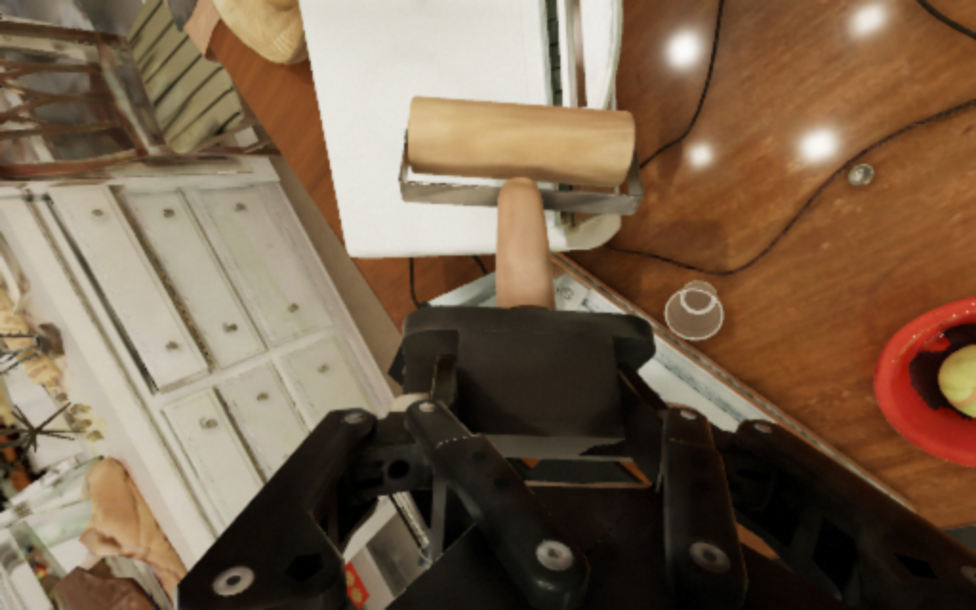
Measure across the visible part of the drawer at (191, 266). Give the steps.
Physical size ~ 64.5 cm
Edges: (151, 192), (243, 361)
Apparent size = sqrt((243 - 151)**2 + (361 - 192)**2) = 192 px
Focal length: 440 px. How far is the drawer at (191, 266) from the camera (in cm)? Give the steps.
Distance from the camera = focal length * physical size / apparent size = 440 * 64.5 / 192 = 147.8 cm
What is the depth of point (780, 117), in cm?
40.5
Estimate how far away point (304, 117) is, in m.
0.682
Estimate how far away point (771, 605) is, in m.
0.072
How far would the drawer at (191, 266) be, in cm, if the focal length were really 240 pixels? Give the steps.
Distance from the camera = focal length * physical size / apparent size = 240 * 64.5 / 192 = 80.6 cm
